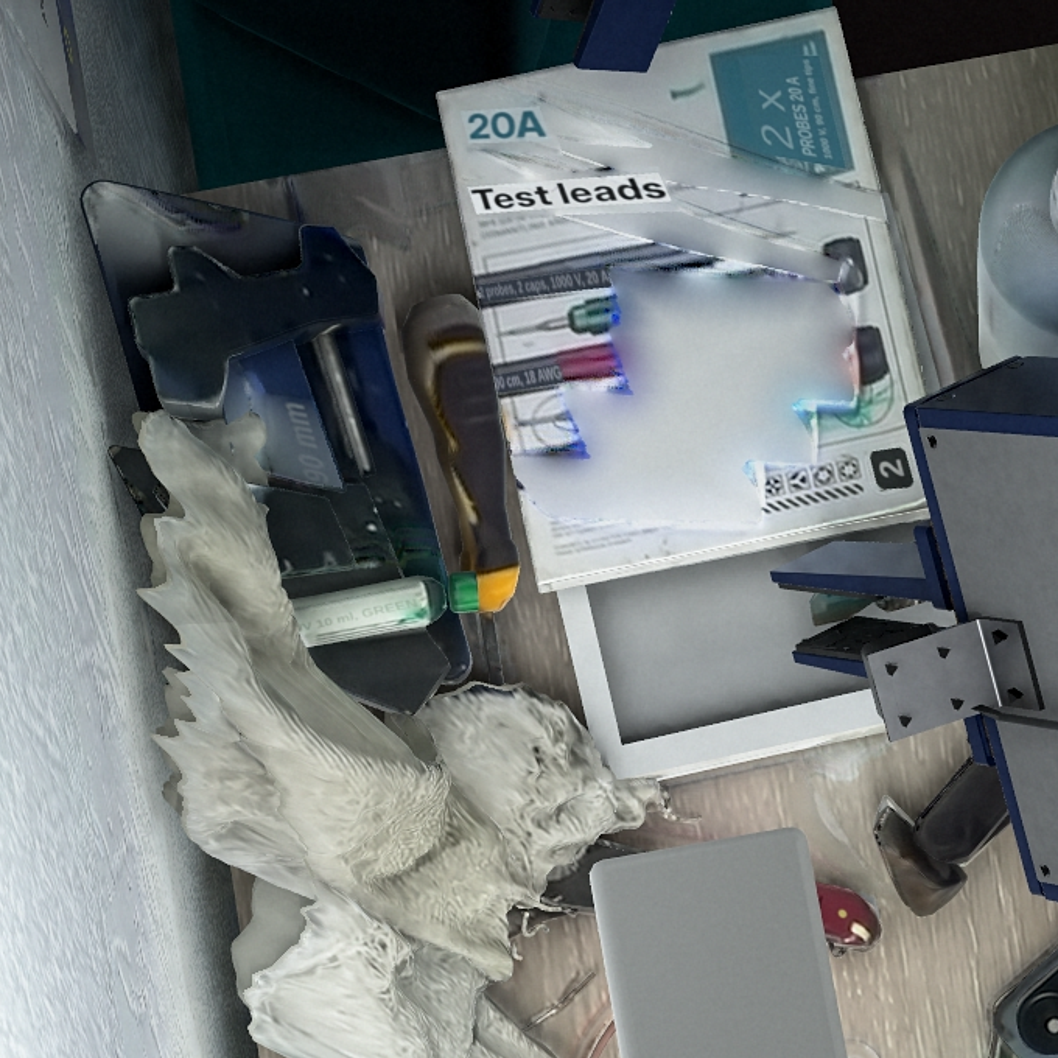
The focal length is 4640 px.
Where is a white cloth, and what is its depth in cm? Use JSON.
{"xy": [296, 791], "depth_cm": 139.3}
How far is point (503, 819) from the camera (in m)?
1.446
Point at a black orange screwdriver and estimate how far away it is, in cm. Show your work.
Location: (462, 433)
Edges: (433, 297), (499, 611)
Apparent size = sqrt((499 - 433)^2 + (611 - 297)^2) = 321 px
Actual size: about 10.4 cm
Distance = focal length * actual size / apparent size = 4640 * 10.4 / 321 = 150.3 cm
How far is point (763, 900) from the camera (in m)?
0.831
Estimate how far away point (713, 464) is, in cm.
147.4
